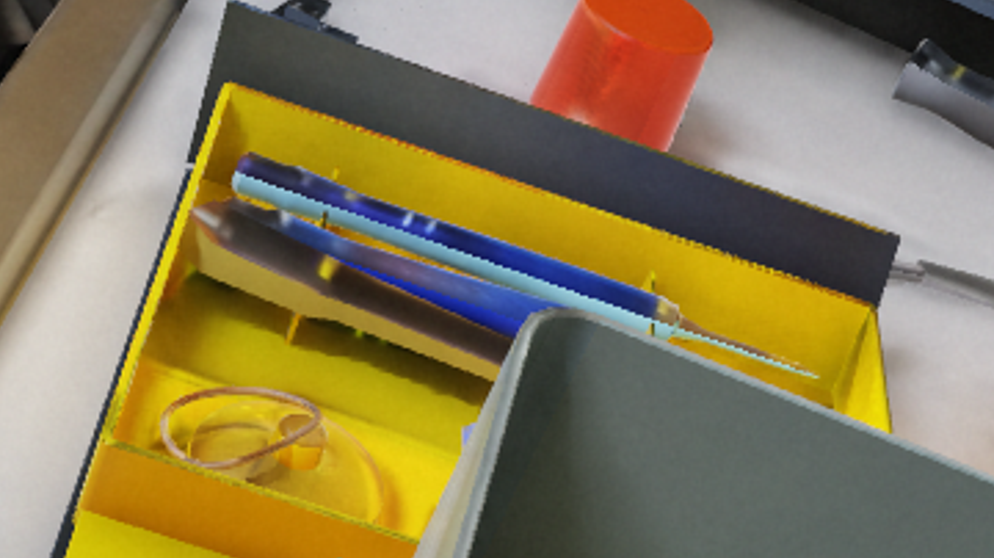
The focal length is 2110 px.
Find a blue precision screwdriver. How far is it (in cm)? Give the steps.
Pixel: (666, 321)
Edge pixels: (234, 168), (817, 377)
Size in the image = √((817 - 234)² + (377 - 168)²) = 619 px
True size ≈ 12.6 cm
Distance = focal length · true size / size in the image = 2110 · 12.6 / 619 = 42.9 cm
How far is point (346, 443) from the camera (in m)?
0.383
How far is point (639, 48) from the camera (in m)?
0.484
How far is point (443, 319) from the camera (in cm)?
40.6
